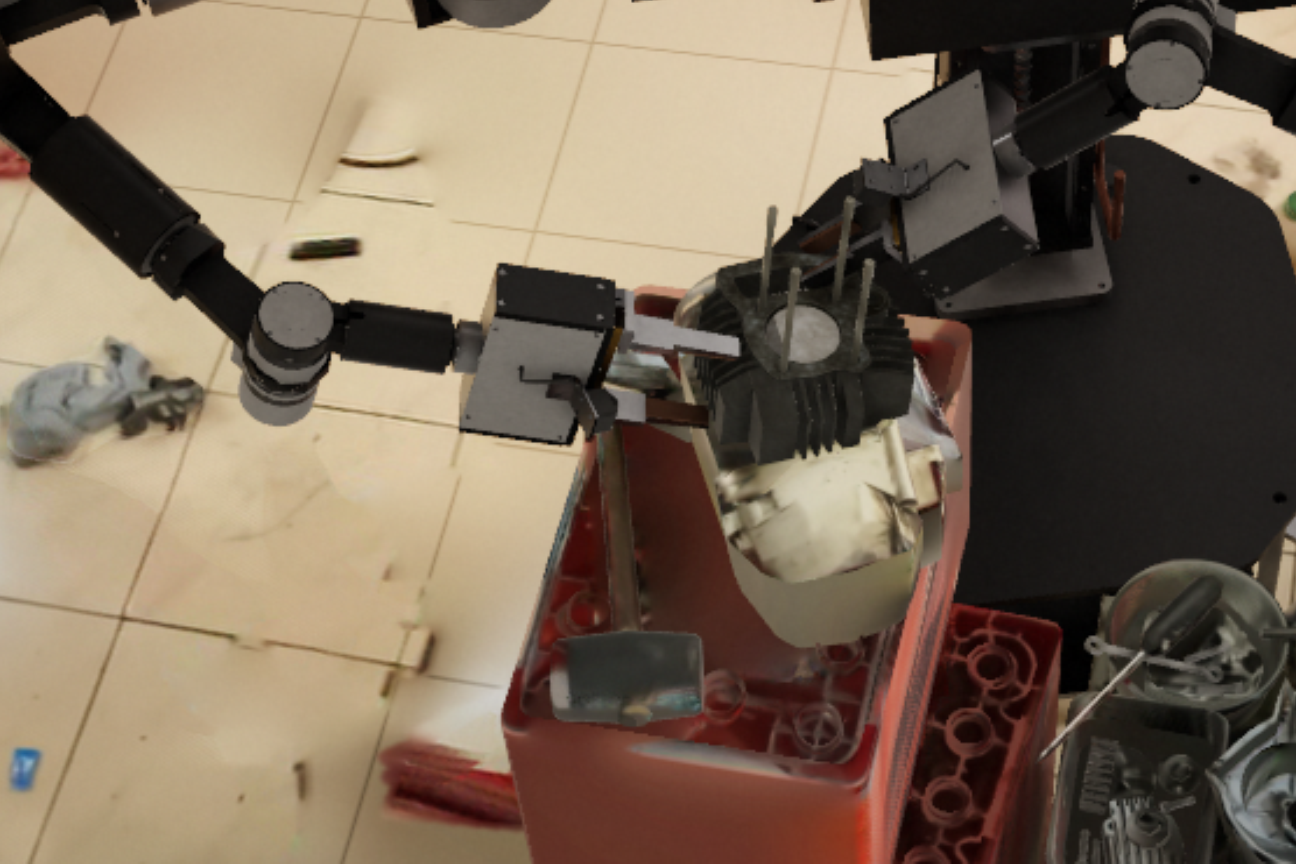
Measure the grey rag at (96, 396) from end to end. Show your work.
True size: about 19.8 cm
Edge pixels: (9, 420), (181, 373)
Size in pixels = sqrt((181 - 9)^2 + (420 - 373)^2) = 178 px
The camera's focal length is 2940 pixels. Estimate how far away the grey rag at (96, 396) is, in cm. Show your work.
Distance = focal length * true size / size in pixels = 2940 * 19.8 / 178 = 327.0 cm
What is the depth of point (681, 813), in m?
2.14
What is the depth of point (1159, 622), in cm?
231.9
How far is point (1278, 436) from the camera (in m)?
2.73
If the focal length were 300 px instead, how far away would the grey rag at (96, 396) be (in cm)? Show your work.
Distance = focal length * true size / size in pixels = 300 * 19.8 / 178 = 33.4 cm
